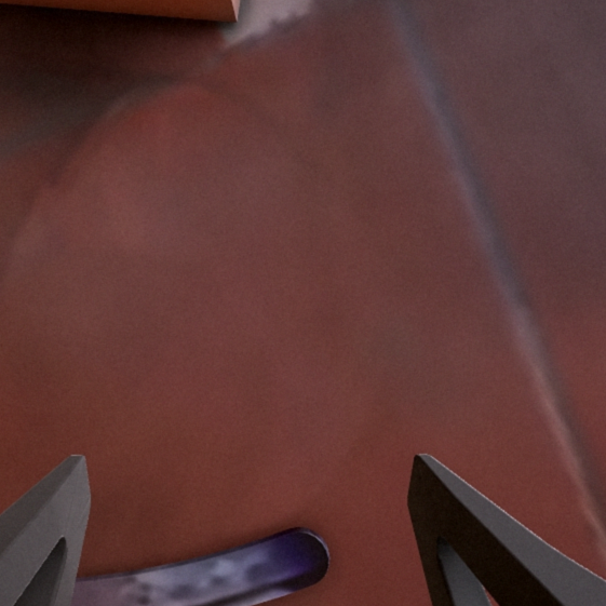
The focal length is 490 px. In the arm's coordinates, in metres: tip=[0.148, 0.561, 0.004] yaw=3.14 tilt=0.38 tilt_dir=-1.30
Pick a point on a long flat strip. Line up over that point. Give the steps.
Long flat strip: at (230, 571)
Going straight down, the gripper lands at: (266, 377)
Gap right in the picture ≈ -0.013 m
Gap up in the picture ≈ -0.071 m
Picture right, in the arm's axes = (cos(yaw), sin(yaw)) = (cos(3.14), sin(3.14)) = (-1.000, 0.002)
Picture up, in the arm's axes = (-sin(yaw), cos(yaw)) = (-0.002, -1.000)
Move = gap right × picture right + gap up × picture up = -0.013 × (-1.000, 0.002) + (-0.071) × (-0.002, -1.000) = (0.013, 0.071) m
Goal = tip + move = (0.148, 0.561) + (0.013, 0.071) = (0.161, 0.632) m
Distance to move = √(0.013² + 0.071²) = 0.072 m
Lined up to begin with (within 0.02 m)? 0.072 ≥ 0.02, so no
